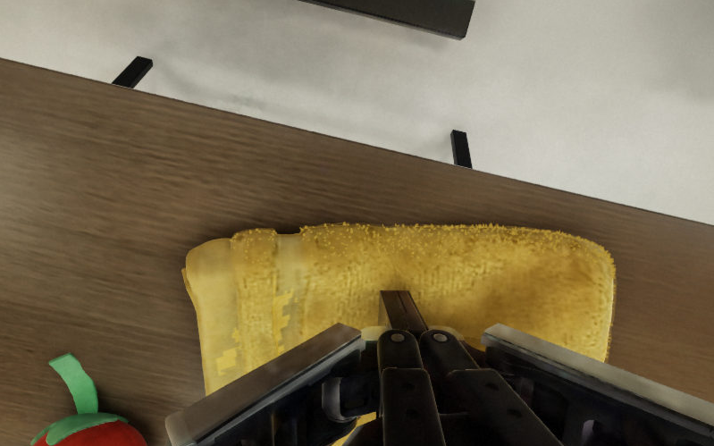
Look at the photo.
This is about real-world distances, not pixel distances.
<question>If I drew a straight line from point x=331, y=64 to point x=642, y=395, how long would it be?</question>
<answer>822 millimetres.</answer>
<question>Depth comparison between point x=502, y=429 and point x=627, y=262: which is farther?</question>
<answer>Point x=627, y=262.</answer>
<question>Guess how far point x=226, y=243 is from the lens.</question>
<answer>161 millimetres.</answer>
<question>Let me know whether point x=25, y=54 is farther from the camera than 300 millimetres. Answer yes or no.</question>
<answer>Yes.</answer>
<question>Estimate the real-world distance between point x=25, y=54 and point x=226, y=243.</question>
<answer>942 millimetres.</answer>
